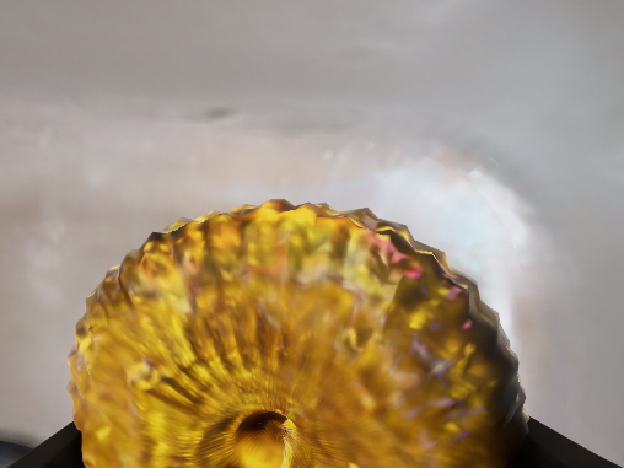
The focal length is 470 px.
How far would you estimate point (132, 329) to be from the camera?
7.7cm

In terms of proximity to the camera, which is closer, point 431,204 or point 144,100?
point 144,100

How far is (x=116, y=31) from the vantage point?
95 mm

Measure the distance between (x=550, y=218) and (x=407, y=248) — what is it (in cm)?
8.7

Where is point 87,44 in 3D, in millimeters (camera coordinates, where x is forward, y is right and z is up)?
(102, -50, 42)

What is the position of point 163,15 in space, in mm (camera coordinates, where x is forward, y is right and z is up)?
(87, -28, 42)

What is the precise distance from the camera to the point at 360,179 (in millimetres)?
157

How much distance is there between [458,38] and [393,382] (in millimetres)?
68

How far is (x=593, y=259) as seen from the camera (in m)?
0.14

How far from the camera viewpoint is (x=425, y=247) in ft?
0.28

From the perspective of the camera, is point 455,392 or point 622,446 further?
point 622,446

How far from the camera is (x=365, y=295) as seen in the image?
73 mm

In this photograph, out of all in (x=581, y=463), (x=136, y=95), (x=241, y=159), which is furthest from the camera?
(x=241, y=159)

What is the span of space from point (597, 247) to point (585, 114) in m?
0.04

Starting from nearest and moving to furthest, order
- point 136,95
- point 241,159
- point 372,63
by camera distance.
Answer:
1. point 372,63
2. point 136,95
3. point 241,159

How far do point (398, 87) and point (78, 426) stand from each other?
10.6cm

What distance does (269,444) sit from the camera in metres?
0.09

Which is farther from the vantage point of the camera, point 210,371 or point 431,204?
point 431,204

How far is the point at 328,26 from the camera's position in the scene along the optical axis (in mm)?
91

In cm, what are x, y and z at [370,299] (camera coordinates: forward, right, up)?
(7.3, 0.9, -1.0)

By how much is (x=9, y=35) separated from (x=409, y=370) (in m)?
0.11

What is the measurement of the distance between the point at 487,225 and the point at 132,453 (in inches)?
4.94

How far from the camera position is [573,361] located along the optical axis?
14.7 cm
